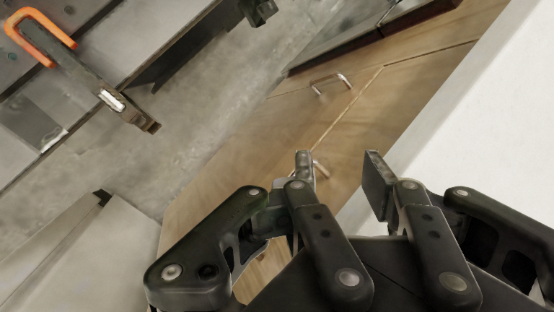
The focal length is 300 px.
The scene depth at the oven door near (346, 39) is 54.3 cm.
The scene depth at the spot at pixel (128, 232) is 74.9 cm.
The scene depth at the spot at pixel (66, 193) is 88.2 cm.
The scene depth at the spot at pixel (173, 35) is 25.3 cm.
The scene depth at the spot at pixel (10, 239) is 85.0 cm.
The scene depth at the spot at pixel (377, 136) is 27.7 cm.
The spot at pixel (462, 94) has a depth from the camera of 19.3 cm.
